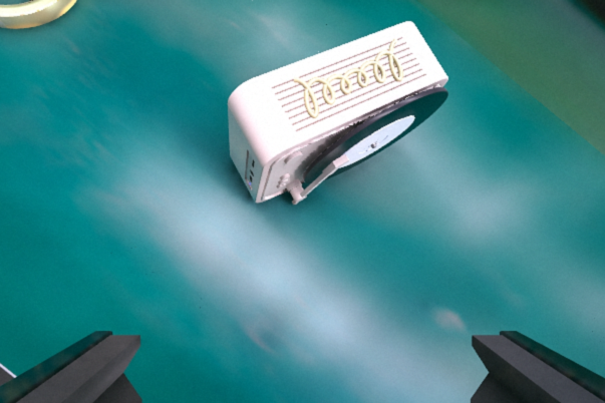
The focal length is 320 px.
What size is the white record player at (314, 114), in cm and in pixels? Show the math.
Real size: about 13.5 cm
Edges: (234, 164), (428, 45)
Size in pixels = sqrt((428 - 234)^2 + (164 - 45)^2) = 228 px
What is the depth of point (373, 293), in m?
0.25
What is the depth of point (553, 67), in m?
0.36
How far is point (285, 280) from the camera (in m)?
0.24
